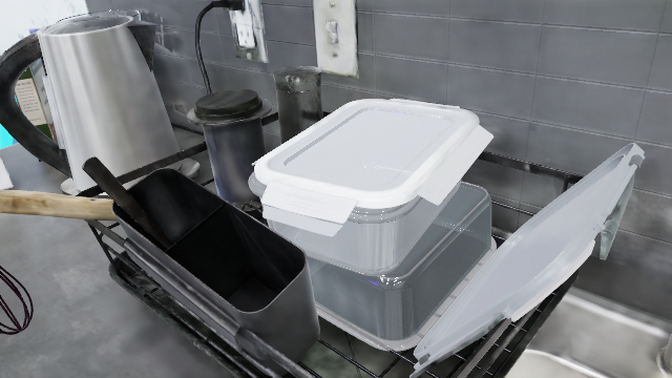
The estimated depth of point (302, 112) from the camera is 583 mm.
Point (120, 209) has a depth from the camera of 371 mm.
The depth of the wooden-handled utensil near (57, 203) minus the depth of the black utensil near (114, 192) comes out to 57 mm.
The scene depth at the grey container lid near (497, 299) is 338 mm.
